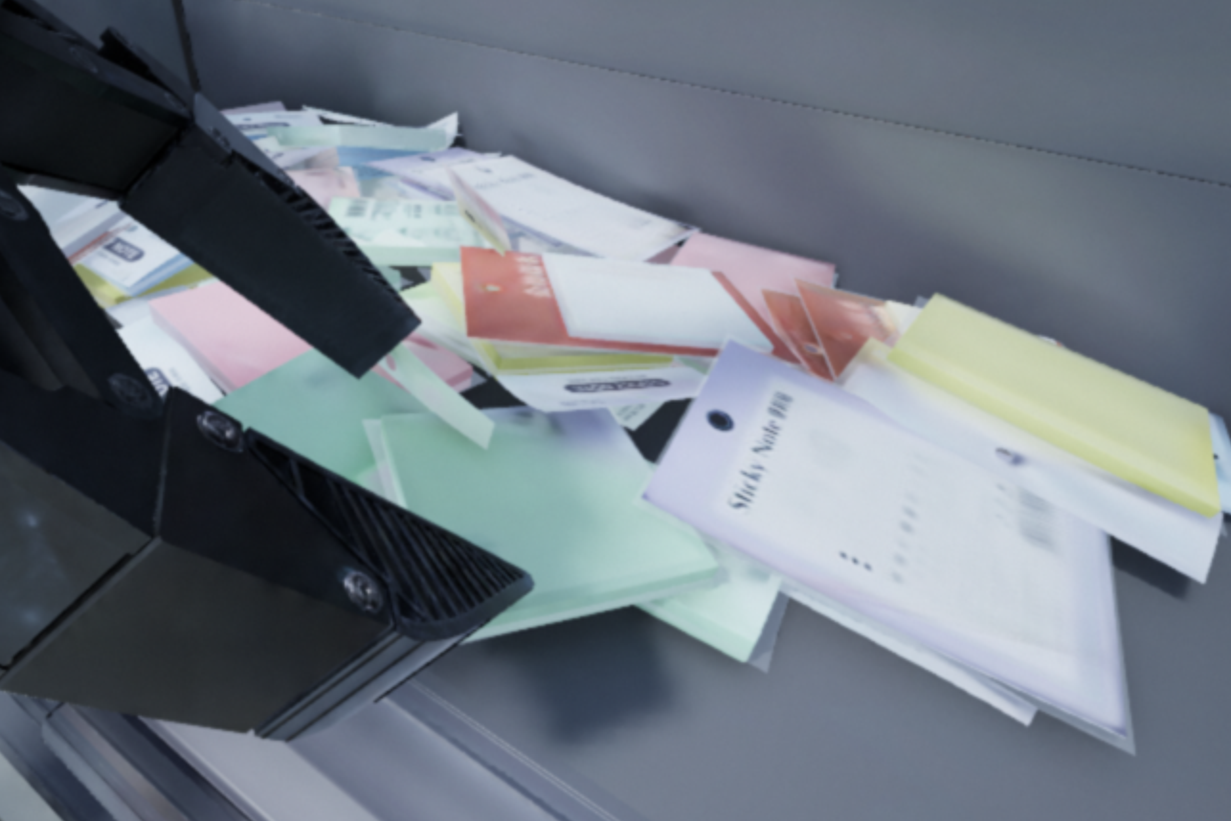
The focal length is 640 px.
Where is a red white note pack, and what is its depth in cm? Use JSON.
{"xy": [693, 318], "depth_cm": 25.1}
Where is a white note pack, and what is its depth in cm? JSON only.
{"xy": [569, 219], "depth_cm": 34.1}
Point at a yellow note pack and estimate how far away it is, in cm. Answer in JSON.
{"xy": [988, 395], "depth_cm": 21.8}
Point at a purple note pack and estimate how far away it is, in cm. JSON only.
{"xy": [783, 515], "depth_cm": 18.4}
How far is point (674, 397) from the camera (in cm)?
21.5
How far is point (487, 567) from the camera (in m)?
0.110
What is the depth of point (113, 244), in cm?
28.1
